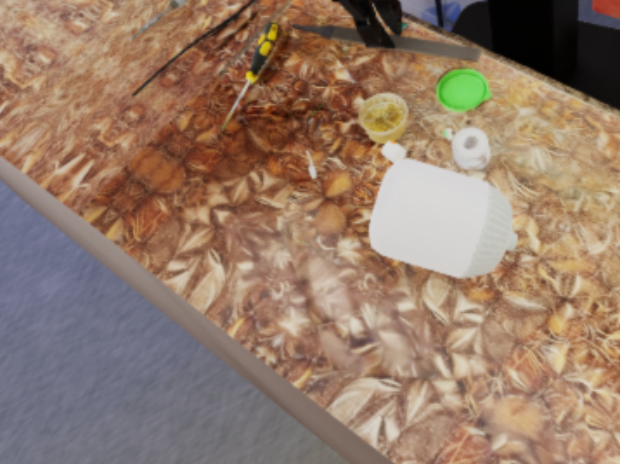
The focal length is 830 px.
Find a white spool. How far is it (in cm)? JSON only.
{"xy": [463, 148], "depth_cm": 114.8}
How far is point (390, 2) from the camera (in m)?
1.257
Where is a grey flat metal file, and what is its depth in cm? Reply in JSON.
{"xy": [414, 47], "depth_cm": 127.9}
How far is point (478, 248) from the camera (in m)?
0.989
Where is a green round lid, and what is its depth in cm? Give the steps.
Position in the image: (468, 90)
Edge pixels: (438, 101), (484, 78)
Apparent size = sqrt((484 - 438)^2 + (101 - 78)^2) = 51 px
Physical size ≈ 7.6 cm
Distance from the camera = focal length * physical size / apparent size = 830 * 7.6 / 51 = 123.7 cm
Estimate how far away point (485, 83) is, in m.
1.223
